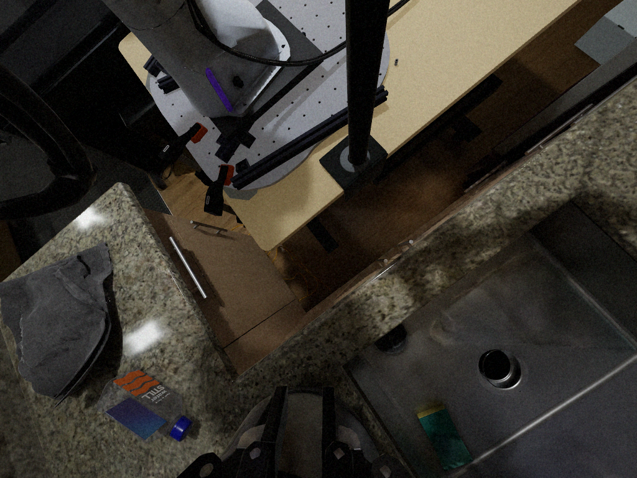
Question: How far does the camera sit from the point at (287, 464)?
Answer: The depth of the point at (287, 464) is 21.8 cm.

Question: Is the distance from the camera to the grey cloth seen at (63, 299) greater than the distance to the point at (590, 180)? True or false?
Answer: True.

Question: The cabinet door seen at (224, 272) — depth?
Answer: The depth at the cabinet door seen at (224, 272) is 70.9 cm.

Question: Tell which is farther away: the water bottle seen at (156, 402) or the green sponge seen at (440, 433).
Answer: Of the two, the water bottle seen at (156, 402) and the green sponge seen at (440, 433), the farther is the green sponge.

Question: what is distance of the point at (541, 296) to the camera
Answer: The photo places the point at (541, 296) at a depth of 46.8 cm.

